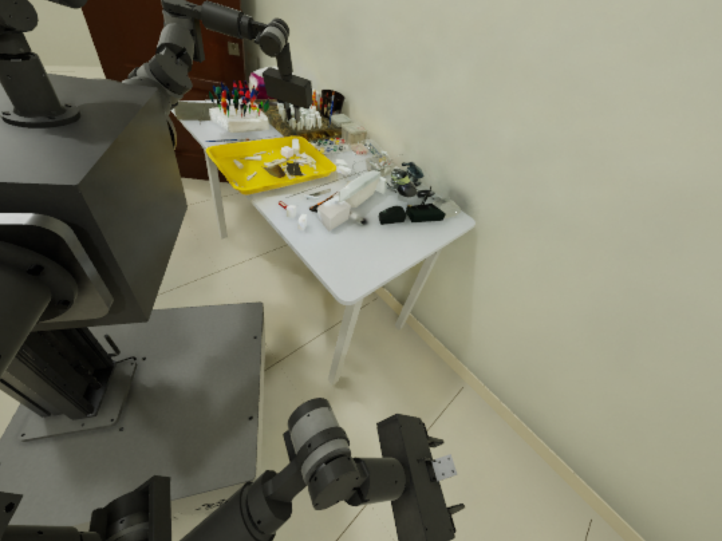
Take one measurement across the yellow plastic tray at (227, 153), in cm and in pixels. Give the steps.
Actual size ≈ 35.5 cm
Edges: (221, 171), (328, 158)
Apparent size = sqrt((328 - 221)^2 + (171 - 158)^2) = 108 px
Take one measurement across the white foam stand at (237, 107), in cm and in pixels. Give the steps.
Actual size ≈ 18.3 cm
Edges: (236, 85), (240, 132)
Apparent size = sqrt((240 - 236)^2 + (132 - 85)^2) = 47 px
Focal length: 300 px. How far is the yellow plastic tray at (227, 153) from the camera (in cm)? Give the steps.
Distance = focal length * actual size / apparent size = 300 * 35.5 / 108 = 98.6 cm
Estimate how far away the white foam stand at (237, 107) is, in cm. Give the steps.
Distance = focal length * actual size / apparent size = 300 * 18.3 / 47 = 116.8 cm
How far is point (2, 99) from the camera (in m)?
0.370
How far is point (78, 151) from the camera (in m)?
0.329
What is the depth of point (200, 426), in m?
0.811
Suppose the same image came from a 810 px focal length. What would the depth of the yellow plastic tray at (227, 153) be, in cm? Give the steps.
Distance = focal length * actual size / apparent size = 810 * 35.5 / 108 = 266.2 cm
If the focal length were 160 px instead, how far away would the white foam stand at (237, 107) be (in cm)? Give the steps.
Distance = focal length * actual size / apparent size = 160 * 18.3 / 47 = 62.3 cm
